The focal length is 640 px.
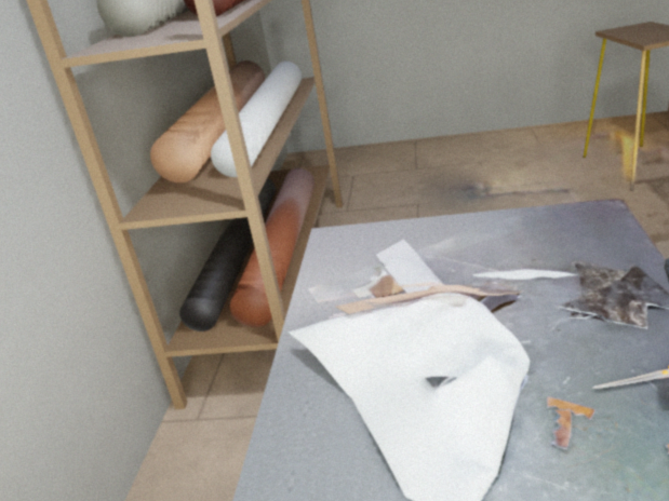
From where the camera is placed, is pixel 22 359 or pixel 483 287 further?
pixel 22 359

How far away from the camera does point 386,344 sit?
1.245 meters

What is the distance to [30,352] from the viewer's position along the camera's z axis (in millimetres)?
1813

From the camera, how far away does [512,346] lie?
119.8 centimetres

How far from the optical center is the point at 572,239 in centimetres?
164.4

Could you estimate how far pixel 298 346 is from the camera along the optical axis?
141.5cm

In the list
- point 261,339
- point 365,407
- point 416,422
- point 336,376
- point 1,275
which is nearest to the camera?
point 416,422

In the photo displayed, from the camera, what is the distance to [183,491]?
221.6 cm

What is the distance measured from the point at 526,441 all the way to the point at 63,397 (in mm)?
1440

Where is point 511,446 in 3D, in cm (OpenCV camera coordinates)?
(29.8, 32.9, 105.7)

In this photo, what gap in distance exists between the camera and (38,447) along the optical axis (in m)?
1.800

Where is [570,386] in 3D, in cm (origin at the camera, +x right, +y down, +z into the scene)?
(43.5, 25.0, 116.3)

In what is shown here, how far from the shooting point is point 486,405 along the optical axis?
41.68 inches

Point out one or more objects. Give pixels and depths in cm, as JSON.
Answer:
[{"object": "large white folded hide", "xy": [449, 441], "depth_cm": 102.2}, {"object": "long brown leather offcut", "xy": [409, 297], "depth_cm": 133.5}]

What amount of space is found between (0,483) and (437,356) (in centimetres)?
121.0

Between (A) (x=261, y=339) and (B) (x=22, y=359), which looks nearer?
(B) (x=22, y=359)

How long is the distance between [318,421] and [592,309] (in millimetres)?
635

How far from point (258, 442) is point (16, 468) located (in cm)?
91.1
